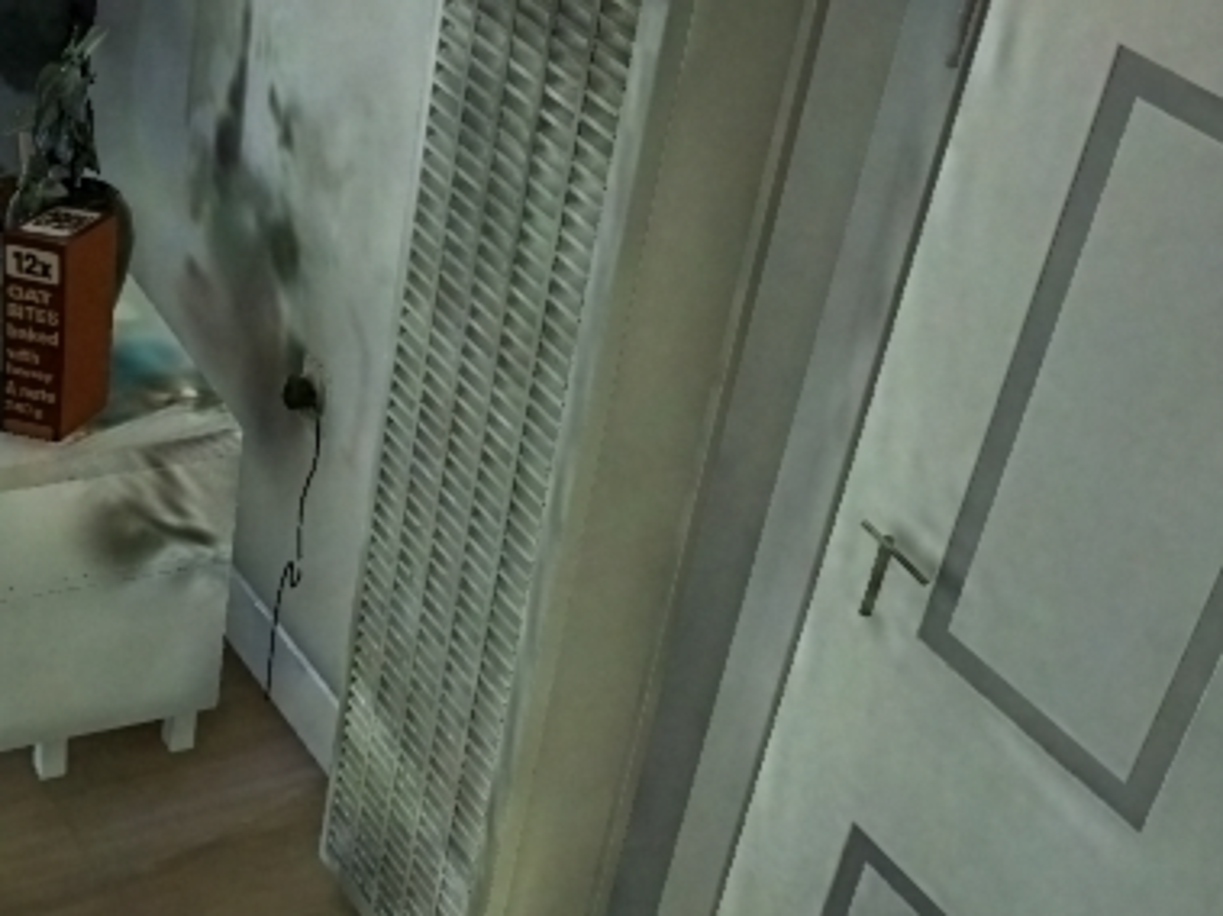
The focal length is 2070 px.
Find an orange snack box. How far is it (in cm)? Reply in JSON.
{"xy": [56, 356], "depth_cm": 273.7}
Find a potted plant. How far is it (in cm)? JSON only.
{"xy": [75, 117], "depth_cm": 262.0}
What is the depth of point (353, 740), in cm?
273.6
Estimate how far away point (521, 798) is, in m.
2.406
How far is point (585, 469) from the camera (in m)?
2.141
